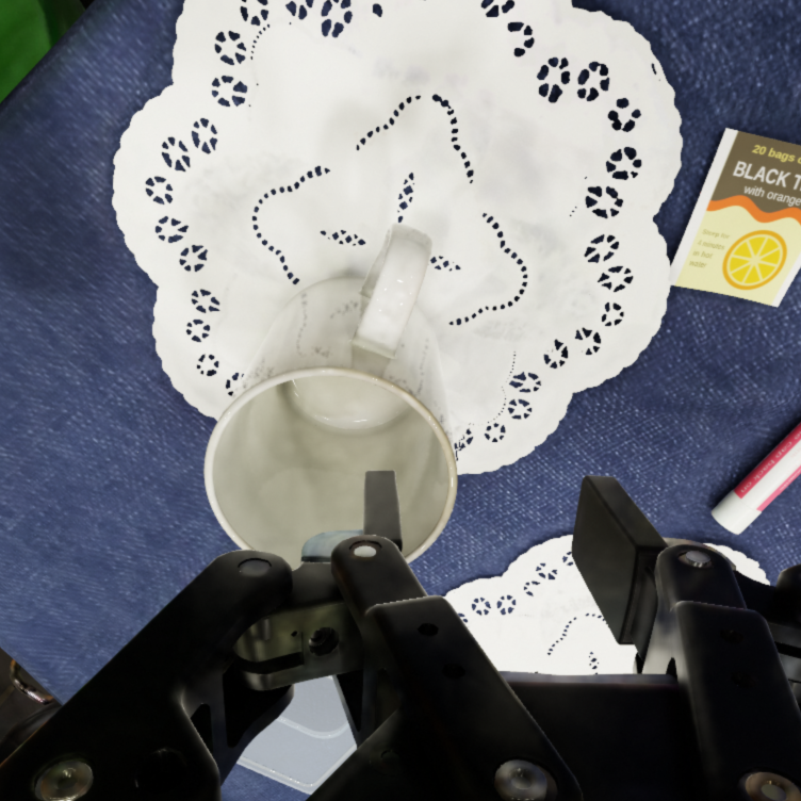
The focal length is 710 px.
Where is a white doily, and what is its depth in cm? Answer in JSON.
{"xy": [397, 59], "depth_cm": 28.6}
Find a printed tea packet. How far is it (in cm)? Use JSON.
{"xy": [798, 189], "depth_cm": 30.3}
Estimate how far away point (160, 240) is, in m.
0.330
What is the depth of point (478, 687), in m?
0.085
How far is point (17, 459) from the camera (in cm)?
40.4
